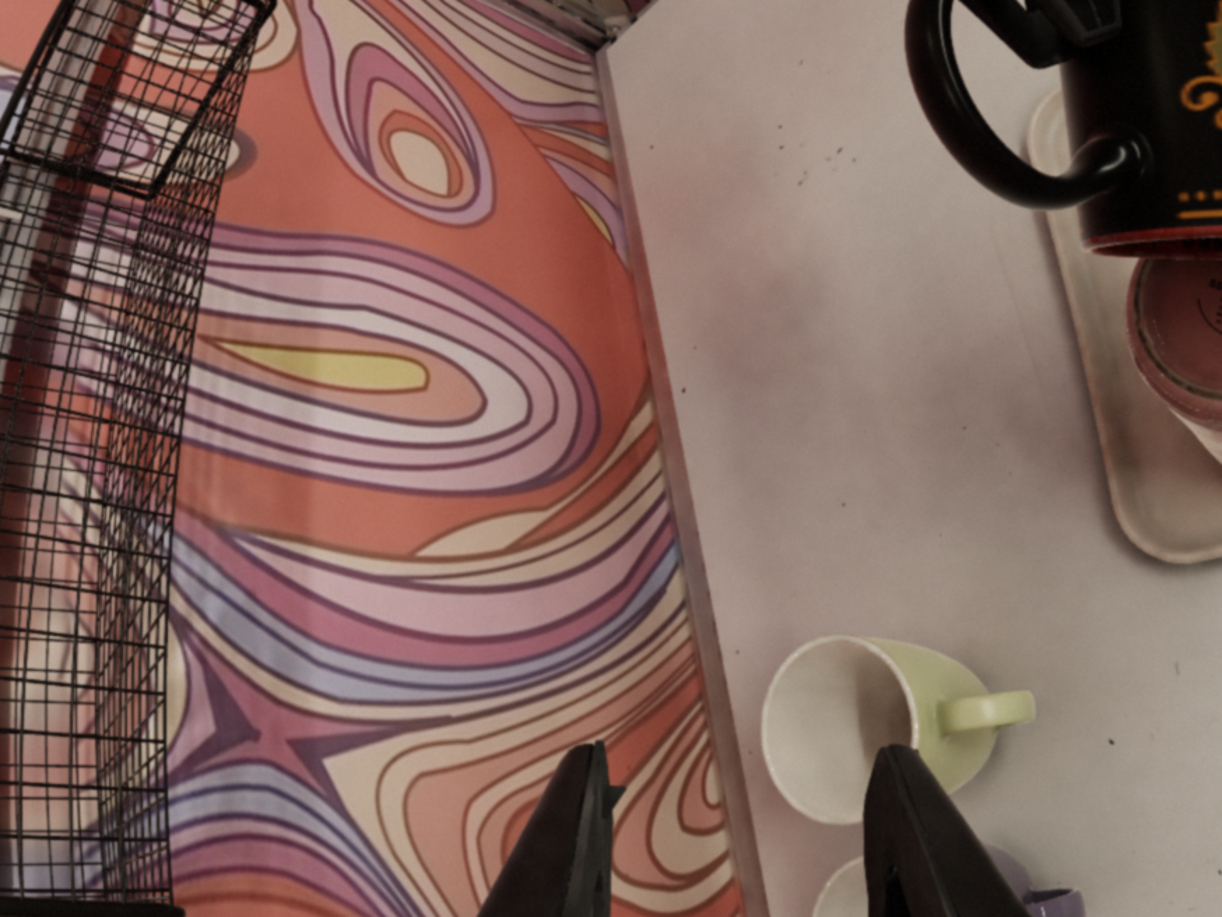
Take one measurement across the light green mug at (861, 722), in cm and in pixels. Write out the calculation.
Actual size ~ 10.9 cm
Opposite edges: (763, 755), (982, 683)
Apparent size = sqrt((982 - 763)**2 + (755 - 683)**2) = 231 px
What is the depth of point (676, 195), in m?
0.665
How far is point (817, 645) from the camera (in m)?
0.398
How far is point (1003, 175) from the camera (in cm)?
18.3
